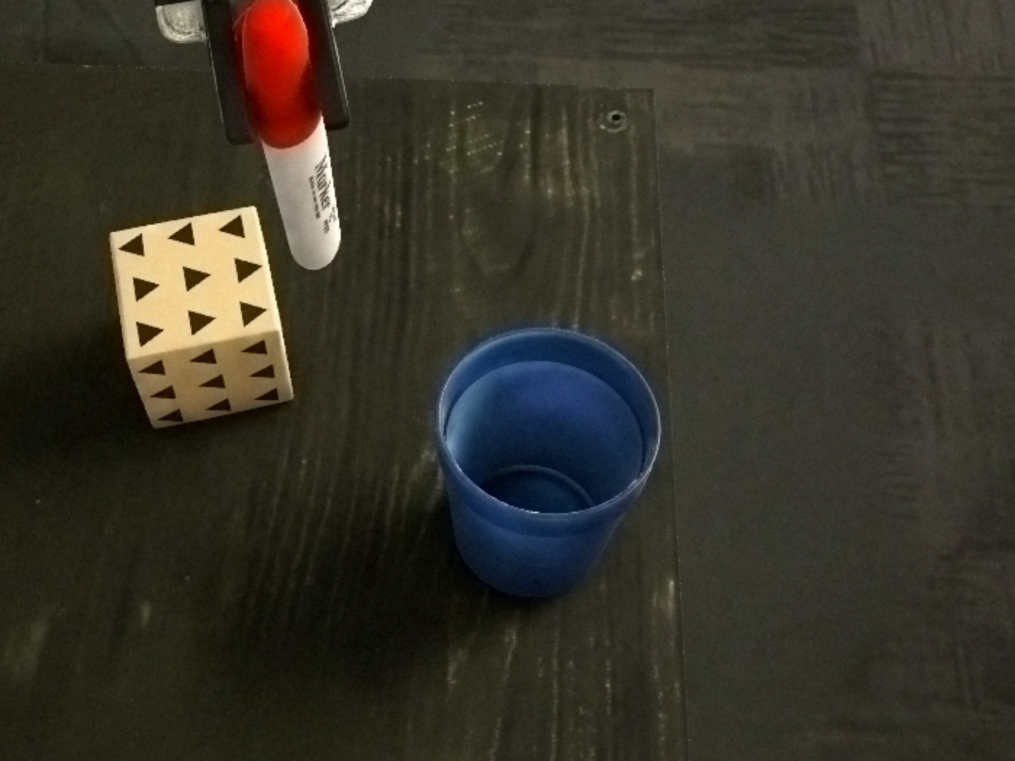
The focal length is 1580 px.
Q: Quick check: width of the puzzle cube at <210, 292>?
A: ~5.7 centimetres
Q: Quick check: width of the blue cup at <556, 479>?
A: ~7.3 centimetres
Q: Depth comparison between the puzzle cube at <210, 292> and the marker at <321, 228>: which is farther?
A: The puzzle cube
Q: What is the distance between the camera and the blue cup at <556, 479>?
A: ~60.7 centimetres
